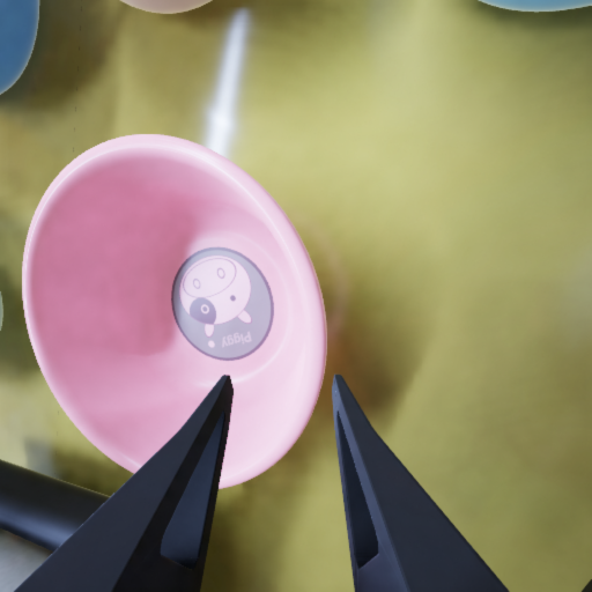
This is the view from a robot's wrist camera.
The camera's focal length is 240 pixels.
Using depth, how far is the spot at x=105, y=435 from the spot at x=94, y=334? (in centimetres) Digits only.
11.9
Compute the depth of the pink basin at pixel x=112, y=302 in camera coordinates. (in centimetres) Digits only.
32.1
In this image, is the spot at x=105, y=435 over 40 centimetres away from the camera?
nope
How much larger is the depth of the spot at x=94, y=334 than that of the spot at x=401, y=475? (in centimetres) Digits only.
23.6
Determine the distance from the spot at x=245, y=420 to the spot at x=263, y=404. (in centimetres) Digits only.
2.5
